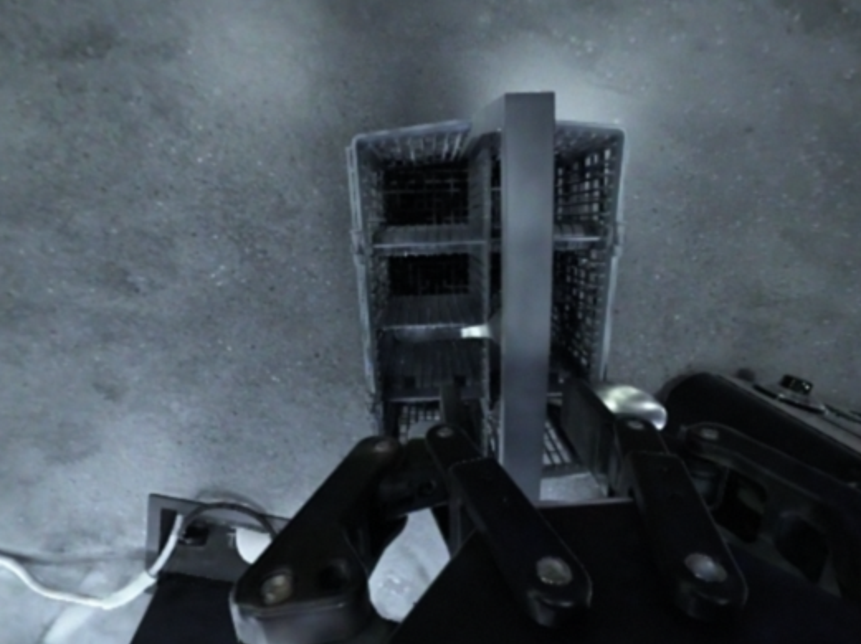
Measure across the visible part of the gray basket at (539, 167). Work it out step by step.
True span ≈ 15.0 cm
Edge pixels: (360, 302), (614, 292)
Span in the image = √((614 - 360)² + (302 - 292)²) = 254 px
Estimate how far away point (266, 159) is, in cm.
32.8
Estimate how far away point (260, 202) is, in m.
0.338
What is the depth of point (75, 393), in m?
0.389
